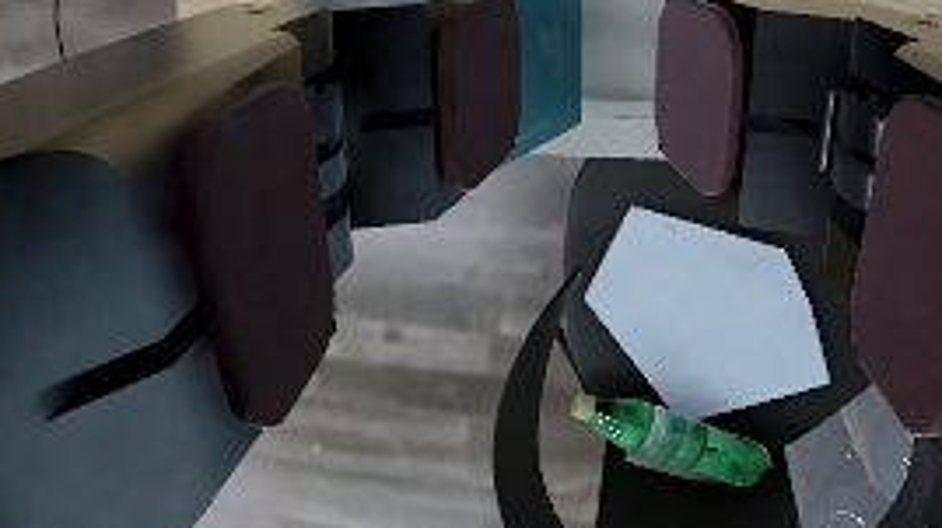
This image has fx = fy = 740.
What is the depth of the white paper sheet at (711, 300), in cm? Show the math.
True size ≈ 23.2 cm
Edges: (609, 329), (796, 276)
Size in the image = √((796 − 609)² + (329 − 276)²) = 194 px
Distance from the camera = focal length × true size / size in the image = 740 × 23.2 / 194 = 88.5 cm
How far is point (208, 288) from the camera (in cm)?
5.3
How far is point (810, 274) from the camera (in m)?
0.86
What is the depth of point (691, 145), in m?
0.12
